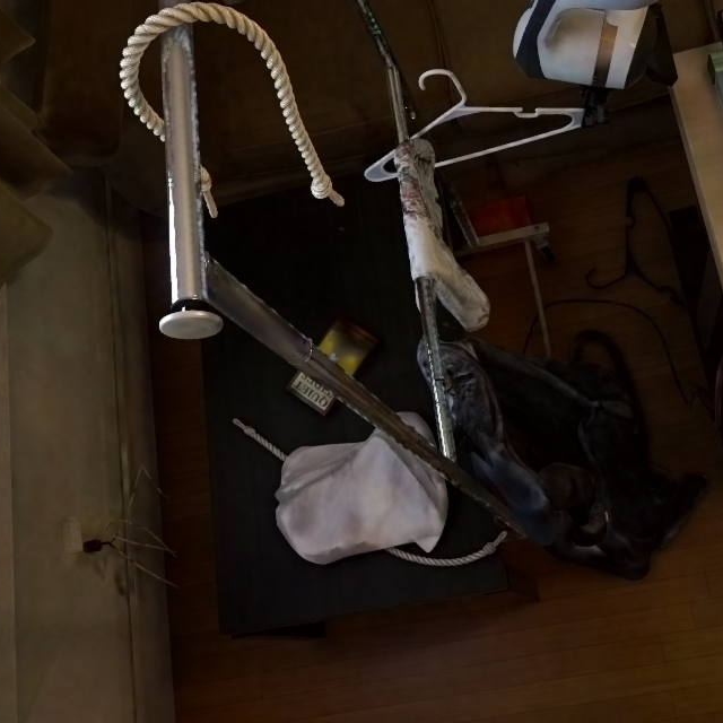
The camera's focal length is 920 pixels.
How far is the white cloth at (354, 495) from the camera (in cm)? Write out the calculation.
Actual size: about 32.3 cm
Endpoints: (279, 504), (446, 485)
Size in the image = sqrt((446 - 279)^2 + (504 - 485)^2) = 168 px
Distance from the camera = focal length * actual size / size in the image = 920 * 32.3 / 168 = 176.9 cm
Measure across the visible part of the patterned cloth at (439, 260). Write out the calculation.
Actual size: about 35.2 cm
Endpoints: (397, 144), (465, 329)
Size in the image = sqrt((465 - 397)^2 + (329 - 144)^2) = 197 px
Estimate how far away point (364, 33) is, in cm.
205.9
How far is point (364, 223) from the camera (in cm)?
192.2
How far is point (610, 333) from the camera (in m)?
2.204
